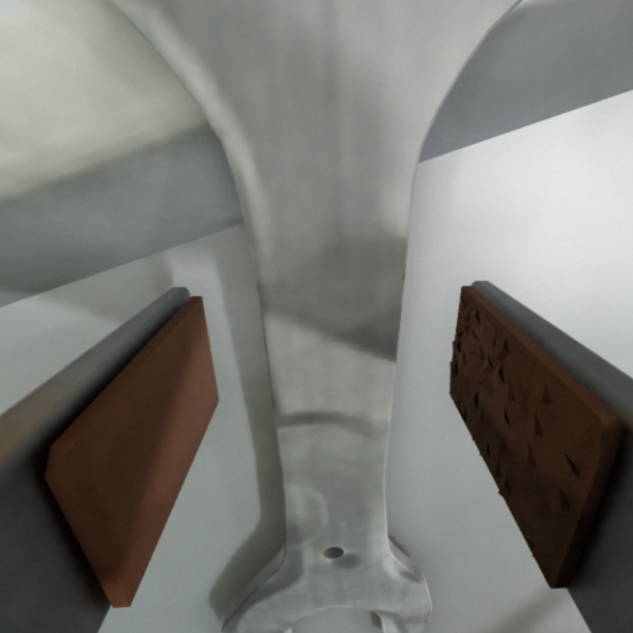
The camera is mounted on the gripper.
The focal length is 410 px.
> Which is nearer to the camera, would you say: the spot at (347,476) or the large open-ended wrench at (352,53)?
The large open-ended wrench at (352,53).
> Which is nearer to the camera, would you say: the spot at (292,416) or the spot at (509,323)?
The spot at (509,323).
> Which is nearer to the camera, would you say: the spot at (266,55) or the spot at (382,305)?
The spot at (266,55).
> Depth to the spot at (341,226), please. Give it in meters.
About 0.079 m.
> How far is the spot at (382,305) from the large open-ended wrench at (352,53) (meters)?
About 0.044 m.
